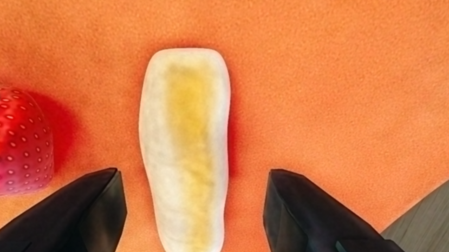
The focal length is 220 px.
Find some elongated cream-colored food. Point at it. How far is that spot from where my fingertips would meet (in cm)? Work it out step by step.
Where the fingertips would meet: at (194, 191), depth ≈ 8.3 cm
Elongated cream-colored food: at (181, 204), depth ≈ 8.3 cm
Ahead = object depth - fingertip depth = 8.3 - 8.3 = 0.0 cm
Right of the fingertips ≈ -0.5 cm
Down from the fingertips ≈ 0.5 cm
Distance = sqrt(ahead^2 + right^2 + down^2) = sqrt(0.0^2 + (-0.5)^2 + 0.5^2) = 0.7 cm
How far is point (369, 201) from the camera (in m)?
0.110
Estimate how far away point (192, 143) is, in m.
0.074
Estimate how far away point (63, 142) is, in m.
0.097
